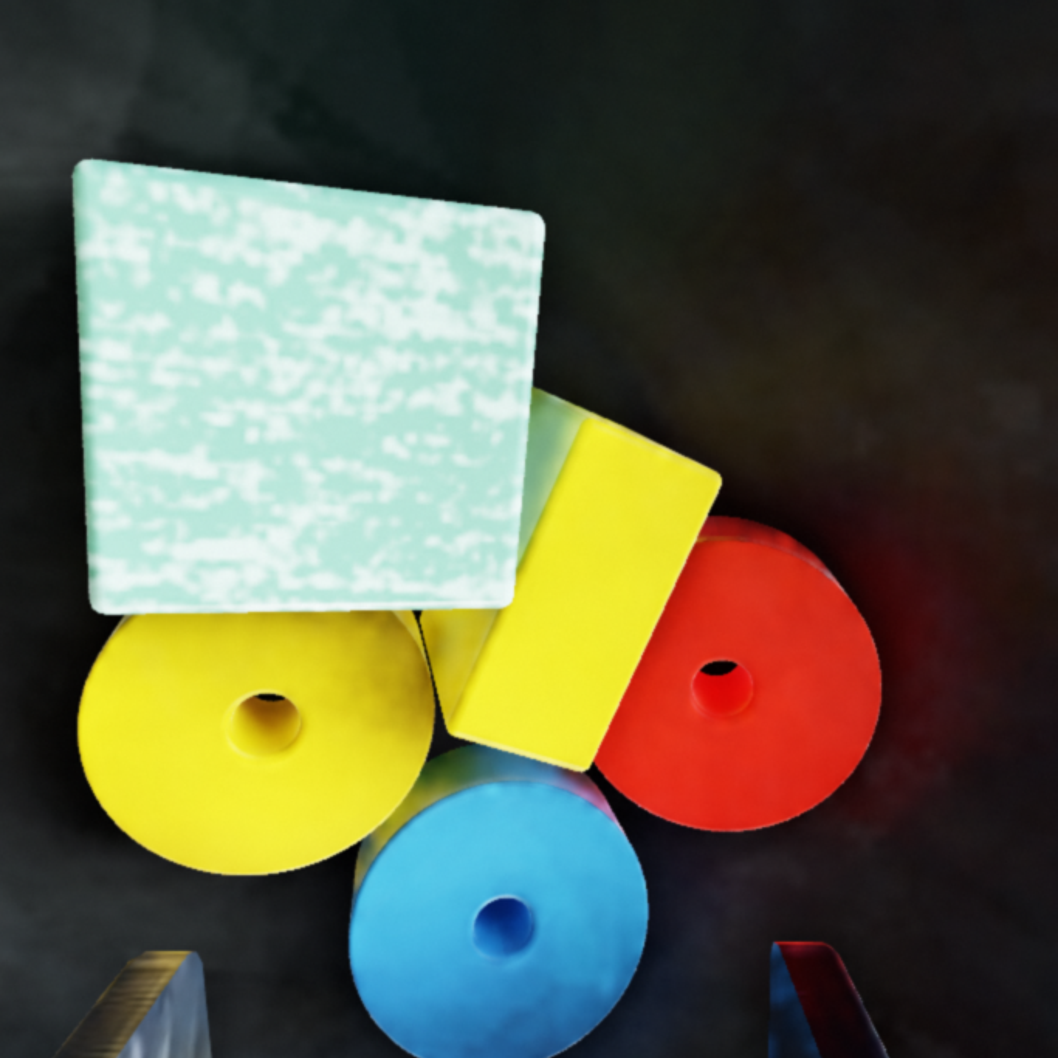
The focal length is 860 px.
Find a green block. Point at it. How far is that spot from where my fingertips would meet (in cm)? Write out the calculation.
Where the fingertips would meet: at (496, 993), depth ≈ 9.5 cm
Green block: at (375, 395), depth ≈ 6.5 cm
Ahead = object depth - fingertip depth = 6.5 - 9.5 = -3.0 cm
Right of the fingertips ≈ -0.7 cm
Down from the fingertips ≈ -6.3 cm
Total distance = √(ahead² + right² + down²) = √((-3.0)² + (-0.7)² + (-6.3)²) = 7.0 cm
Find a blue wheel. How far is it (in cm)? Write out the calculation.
Location: (470, 941)
Edge pixels: (355, 875), (641, 955)
Size in pixels = √((641 - 355)² + (955 - 875)²) = 297 px
Physical size ≈ 3.5 cm
Depth = focal length × physical size / size in pixels = 860 × 3.5 / 297 = 10.1 cm
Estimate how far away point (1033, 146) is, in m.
0.071
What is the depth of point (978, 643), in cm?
9.9
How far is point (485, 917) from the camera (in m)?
0.107
